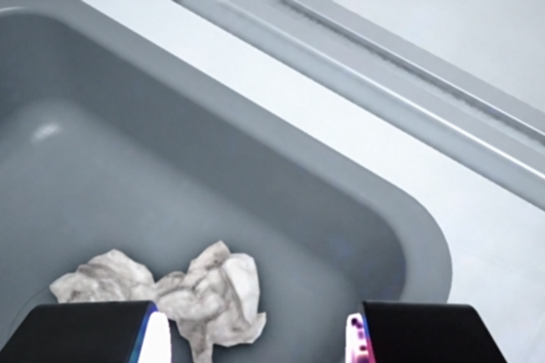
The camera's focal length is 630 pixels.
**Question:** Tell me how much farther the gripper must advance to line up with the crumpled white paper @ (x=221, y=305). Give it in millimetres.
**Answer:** 89 mm

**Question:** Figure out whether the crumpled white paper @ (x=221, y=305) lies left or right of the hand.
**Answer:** left

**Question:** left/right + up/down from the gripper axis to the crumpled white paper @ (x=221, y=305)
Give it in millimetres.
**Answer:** left: 19 mm / down: 61 mm

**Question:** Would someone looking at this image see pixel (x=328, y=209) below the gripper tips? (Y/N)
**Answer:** N

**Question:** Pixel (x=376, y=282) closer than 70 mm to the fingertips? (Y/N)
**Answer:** N

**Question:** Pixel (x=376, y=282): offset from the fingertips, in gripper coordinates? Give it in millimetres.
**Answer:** right: 44 mm / down: 45 mm / forward: 82 mm

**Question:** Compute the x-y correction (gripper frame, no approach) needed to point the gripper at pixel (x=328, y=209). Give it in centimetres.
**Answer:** right: 2.4 cm / down: 1.9 cm

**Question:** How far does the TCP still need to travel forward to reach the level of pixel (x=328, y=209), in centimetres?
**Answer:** 9.5 cm

